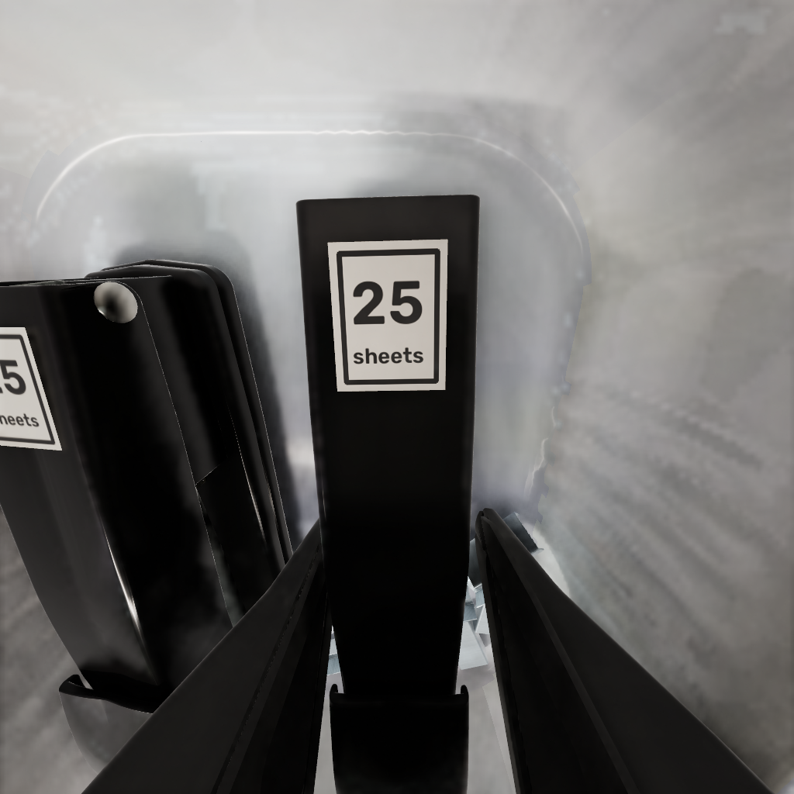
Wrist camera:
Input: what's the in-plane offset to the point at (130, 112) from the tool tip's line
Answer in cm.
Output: Left 5.7 cm / up 10.6 cm
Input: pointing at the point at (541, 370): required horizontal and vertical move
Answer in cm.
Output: Right 3.9 cm / up 5.1 cm
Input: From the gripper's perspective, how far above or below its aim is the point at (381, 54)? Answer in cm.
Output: Up 11.2 cm
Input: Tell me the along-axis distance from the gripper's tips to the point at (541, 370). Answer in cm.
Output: 1.3 cm
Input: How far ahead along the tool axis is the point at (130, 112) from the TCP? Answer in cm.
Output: 1.9 cm
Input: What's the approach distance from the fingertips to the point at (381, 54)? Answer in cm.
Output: 1.0 cm
